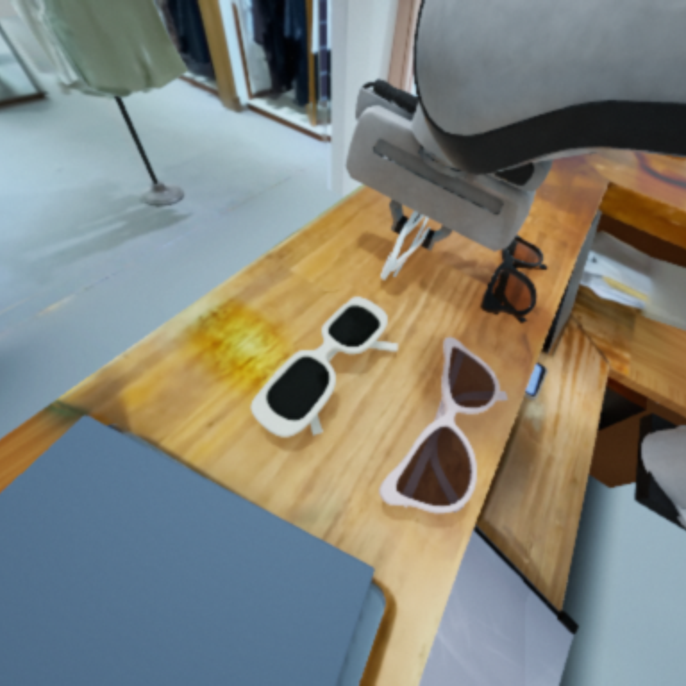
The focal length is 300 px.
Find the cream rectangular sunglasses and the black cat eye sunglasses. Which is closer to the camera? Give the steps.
Cream rectangular sunglasses: at (343, 329), depth ≈ 28.4 cm
Black cat eye sunglasses: at (504, 284), depth ≈ 34.7 cm
Comparison: 28.4 < 34.7
Closer: cream rectangular sunglasses
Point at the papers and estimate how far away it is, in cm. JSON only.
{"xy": [649, 281], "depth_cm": 78.2}
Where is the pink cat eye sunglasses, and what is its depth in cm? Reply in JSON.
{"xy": [442, 483], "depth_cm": 21.9}
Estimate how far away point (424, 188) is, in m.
0.314
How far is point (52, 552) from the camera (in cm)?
17.3
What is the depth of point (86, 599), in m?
0.164
